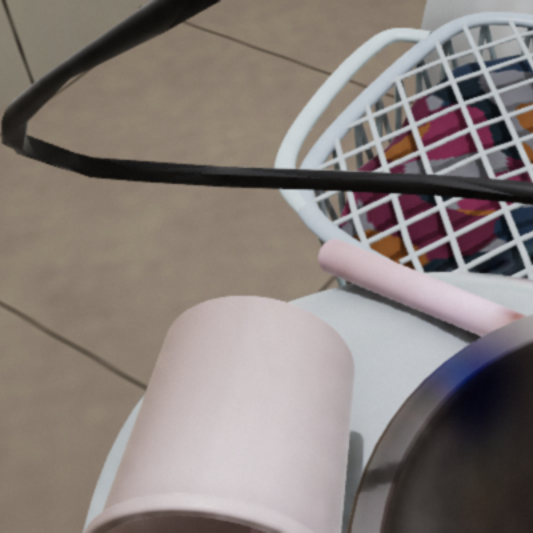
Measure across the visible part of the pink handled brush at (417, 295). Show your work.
Actual size ≈ 2.0 cm
Edge pixels: (413, 307), (426, 275)
Size in the image = √((426 − 413)² + (307 − 275)²) = 35 px
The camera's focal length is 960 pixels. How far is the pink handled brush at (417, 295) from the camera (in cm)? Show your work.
Depth = focal length × actual size / size in the image = 960 × 2.0 / 35 = 54.9 cm
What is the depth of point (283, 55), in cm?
144.6
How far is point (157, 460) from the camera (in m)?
0.371
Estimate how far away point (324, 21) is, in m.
1.501
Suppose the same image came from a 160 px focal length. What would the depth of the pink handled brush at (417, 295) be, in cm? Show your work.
Depth = focal length × actual size / size in the image = 160 × 2.0 / 35 = 9.1 cm
